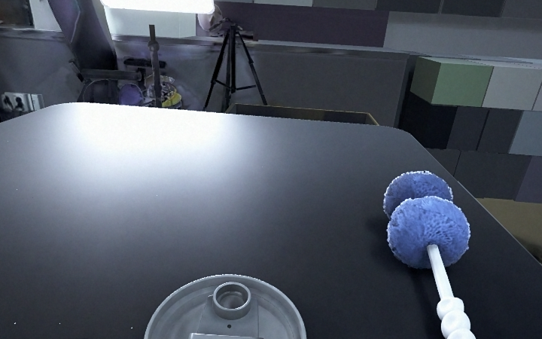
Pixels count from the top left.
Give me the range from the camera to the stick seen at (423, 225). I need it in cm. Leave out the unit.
26.2
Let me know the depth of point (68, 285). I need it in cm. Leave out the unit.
24.2
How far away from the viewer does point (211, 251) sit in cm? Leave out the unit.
28.9
